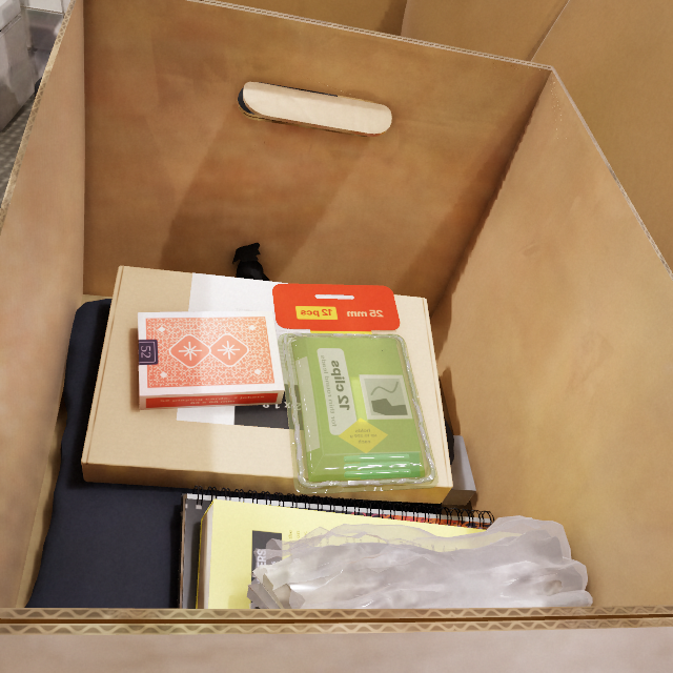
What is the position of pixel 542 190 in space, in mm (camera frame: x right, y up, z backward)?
(139, 99, -508)

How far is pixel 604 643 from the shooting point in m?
0.240

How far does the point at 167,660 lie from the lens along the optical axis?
0.212 meters

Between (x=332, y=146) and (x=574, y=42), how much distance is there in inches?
9.57

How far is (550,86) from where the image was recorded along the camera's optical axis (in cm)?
51.1

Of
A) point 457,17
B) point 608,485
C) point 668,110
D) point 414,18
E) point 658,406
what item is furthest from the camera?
point 414,18

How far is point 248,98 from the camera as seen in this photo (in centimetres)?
49.2

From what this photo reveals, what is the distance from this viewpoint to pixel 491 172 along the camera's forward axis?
0.570 meters

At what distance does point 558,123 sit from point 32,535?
16.94 inches

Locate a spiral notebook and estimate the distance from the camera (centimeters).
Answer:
(191, 509), 44.2 centimeters

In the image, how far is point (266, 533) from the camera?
1.371 feet

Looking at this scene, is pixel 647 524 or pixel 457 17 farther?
pixel 457 17

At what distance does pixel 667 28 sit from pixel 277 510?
1.348 feet

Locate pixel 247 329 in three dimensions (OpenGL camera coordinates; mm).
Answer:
(-60, 5, -508)

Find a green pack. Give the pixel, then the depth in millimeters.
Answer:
[340,428], 482 millimeters

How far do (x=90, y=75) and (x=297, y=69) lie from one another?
133 mm

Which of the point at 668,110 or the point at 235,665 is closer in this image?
the point at 235,665

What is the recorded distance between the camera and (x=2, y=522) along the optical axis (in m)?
0.355

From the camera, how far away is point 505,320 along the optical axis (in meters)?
0.542
